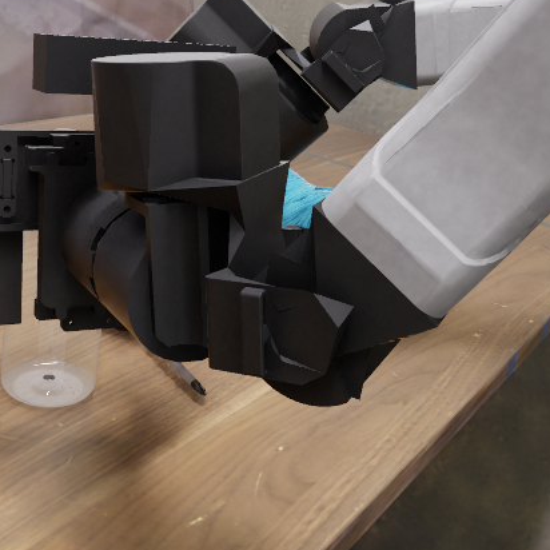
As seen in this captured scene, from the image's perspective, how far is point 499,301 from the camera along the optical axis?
84.3 cm

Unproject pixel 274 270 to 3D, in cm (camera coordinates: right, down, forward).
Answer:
(0.0, -0.2, 31.0)

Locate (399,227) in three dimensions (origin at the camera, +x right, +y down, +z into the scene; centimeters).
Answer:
(4.0, -1.6, 28.4)

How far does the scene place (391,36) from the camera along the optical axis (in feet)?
1.809

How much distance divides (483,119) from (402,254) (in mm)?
50

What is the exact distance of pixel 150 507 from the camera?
476 mm

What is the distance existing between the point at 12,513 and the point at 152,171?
0.744 feet

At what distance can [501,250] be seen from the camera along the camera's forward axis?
11.11 inches

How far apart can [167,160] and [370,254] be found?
8.6 centimetres

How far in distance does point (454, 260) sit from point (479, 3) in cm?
32.9

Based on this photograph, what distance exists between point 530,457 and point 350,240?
124.8cm

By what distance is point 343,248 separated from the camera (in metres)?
0.293

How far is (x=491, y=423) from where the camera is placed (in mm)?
1462

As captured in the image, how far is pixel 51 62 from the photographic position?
1.195 ft

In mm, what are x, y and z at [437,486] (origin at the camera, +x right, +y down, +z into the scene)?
(278, 362, 1545)

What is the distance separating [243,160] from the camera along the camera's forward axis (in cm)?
31.8

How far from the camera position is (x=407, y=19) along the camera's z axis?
21.56 inches

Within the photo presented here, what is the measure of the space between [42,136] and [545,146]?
250 millimetres
